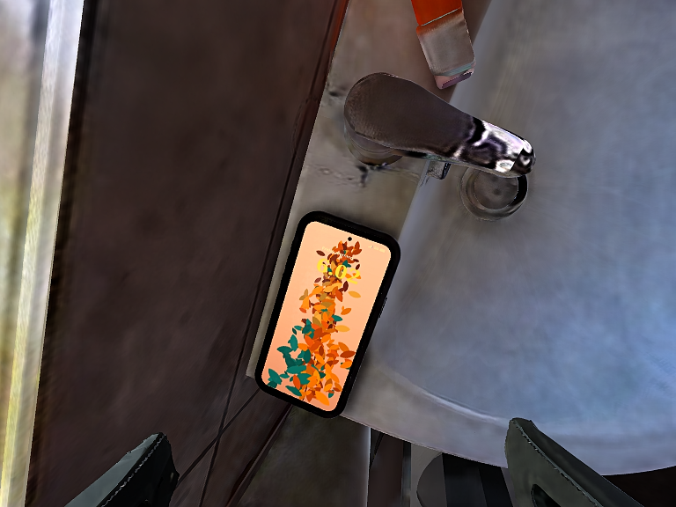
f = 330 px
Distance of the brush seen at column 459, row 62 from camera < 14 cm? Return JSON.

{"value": false}

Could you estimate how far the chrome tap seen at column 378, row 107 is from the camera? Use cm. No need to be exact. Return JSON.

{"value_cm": 16}

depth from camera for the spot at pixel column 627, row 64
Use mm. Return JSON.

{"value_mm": 287}

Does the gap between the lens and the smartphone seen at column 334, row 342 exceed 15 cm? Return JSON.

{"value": true}

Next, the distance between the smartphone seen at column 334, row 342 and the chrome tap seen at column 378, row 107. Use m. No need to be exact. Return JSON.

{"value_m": 0.18}

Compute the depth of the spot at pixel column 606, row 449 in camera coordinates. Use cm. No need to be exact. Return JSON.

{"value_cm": 24}

